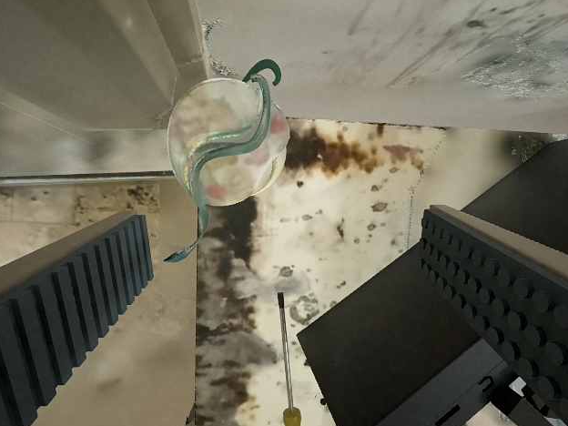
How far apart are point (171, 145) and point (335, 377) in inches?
8.46

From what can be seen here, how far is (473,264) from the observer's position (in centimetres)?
6.6

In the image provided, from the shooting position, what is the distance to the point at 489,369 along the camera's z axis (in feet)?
0.652

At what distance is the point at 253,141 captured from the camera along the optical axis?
22.4 centimetres

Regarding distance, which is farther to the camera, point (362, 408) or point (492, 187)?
point (492, 187)

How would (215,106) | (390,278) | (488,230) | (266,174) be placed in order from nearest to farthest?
1. (488,230)
2. (215,106)
3. (266,174)
4. (390,278)

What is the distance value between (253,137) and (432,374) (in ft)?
0.630

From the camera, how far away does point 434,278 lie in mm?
81

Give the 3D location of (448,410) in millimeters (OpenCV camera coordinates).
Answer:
(102, 122, 197)

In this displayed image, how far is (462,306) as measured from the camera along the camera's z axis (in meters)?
0.069

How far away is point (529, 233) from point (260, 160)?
0.226 m

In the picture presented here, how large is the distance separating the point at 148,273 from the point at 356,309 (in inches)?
10.67

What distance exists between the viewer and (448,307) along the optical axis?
0.790ft

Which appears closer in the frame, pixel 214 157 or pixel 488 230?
pixel 488 230

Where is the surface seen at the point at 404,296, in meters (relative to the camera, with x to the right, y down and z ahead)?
(0.110, 0.076, 0.291)

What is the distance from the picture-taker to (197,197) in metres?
0.223

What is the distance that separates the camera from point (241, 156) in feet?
0.763

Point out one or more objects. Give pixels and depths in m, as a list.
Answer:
- curved teal strip (177, 258): 0.258 m
